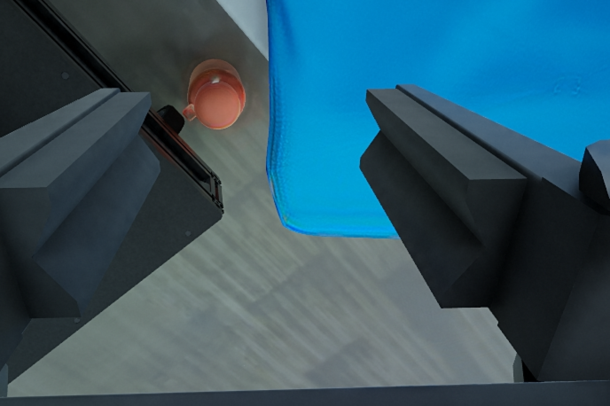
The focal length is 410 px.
The side-to-side move that centers the gripper on pixel <316, 136> is 3.3 centimetres to the right.
For the TCP to aim directly at pixel <600, 131>, the required in-plane correction is 20.0 centimetres to the right and 4.1 centimetres down.
To line up with pixel <481, 99>, the gripper must shift right.
The TCP, moving up or down in the tool frame to center on pixel <316, 136>, needs to go 4.2 centimetres down.
Ignoring sideways offset, pixel <481, 99> is ahead of the fingertips along the approach axis by 11.9 centimetres.
